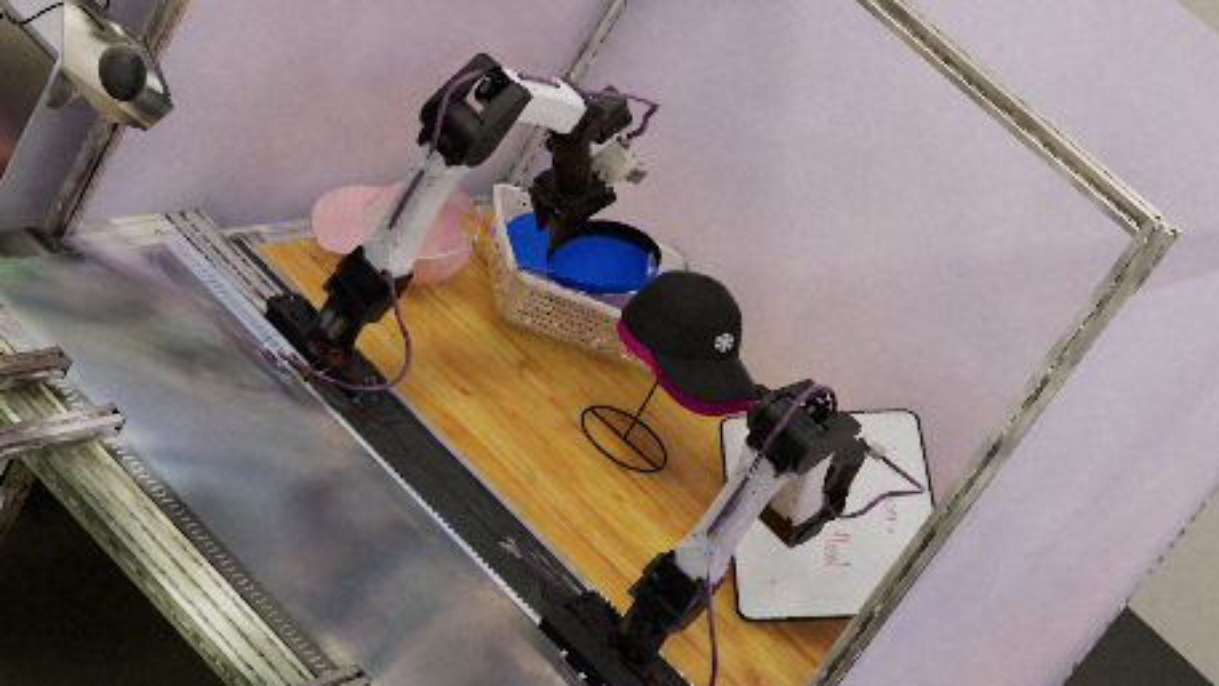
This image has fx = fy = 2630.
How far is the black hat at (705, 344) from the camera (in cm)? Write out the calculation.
Real size ~ 22.7 cm
Endpoints: (652, 277), (749, 400)
Size in pixels = sqrt((749 - 652)**2 + (400 - 277)**2) = 157 px
Depth = focal length * real size / size in pixels = 2630 * 22.7 / 157 = 380.3 cm
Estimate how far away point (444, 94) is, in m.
3.411
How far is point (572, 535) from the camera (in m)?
3.585
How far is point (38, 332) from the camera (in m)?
3.296
